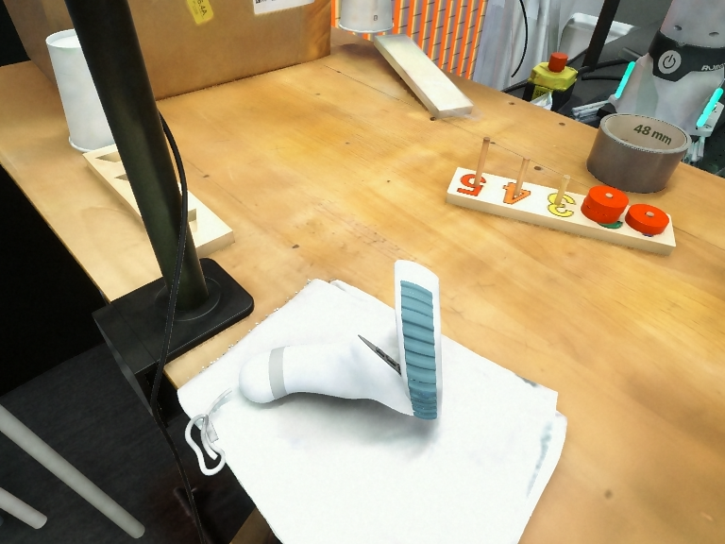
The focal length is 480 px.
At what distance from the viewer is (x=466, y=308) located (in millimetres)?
386

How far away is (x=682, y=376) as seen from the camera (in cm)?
34.6

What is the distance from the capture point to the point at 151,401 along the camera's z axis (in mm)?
334

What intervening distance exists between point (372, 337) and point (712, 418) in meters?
0.236

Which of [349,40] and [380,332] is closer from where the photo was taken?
[380,332]

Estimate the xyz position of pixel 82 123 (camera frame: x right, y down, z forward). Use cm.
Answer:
(-30.2, -16.0, 51.3)

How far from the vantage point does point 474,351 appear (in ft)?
1.163

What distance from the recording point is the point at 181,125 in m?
0.590

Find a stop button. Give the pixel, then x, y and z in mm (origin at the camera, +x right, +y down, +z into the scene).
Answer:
(552, 82), at (375, -373, 940)

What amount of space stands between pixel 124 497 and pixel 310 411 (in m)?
1.018

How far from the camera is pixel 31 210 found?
1058 mm

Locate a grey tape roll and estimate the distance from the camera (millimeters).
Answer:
(652, 163), 494 millimeters

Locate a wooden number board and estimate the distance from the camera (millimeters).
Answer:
[547, 203], 476 millimeters

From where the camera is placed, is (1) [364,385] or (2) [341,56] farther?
(2) [341,56]

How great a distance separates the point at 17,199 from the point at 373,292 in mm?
998

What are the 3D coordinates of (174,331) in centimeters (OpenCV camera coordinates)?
(-13.7, 4.4, 34.6)

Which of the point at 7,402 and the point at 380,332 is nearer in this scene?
the point at 380,332

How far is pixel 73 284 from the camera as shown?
1.223 meters

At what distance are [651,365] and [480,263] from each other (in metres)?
0.152

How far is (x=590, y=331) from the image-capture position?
0.373 meters
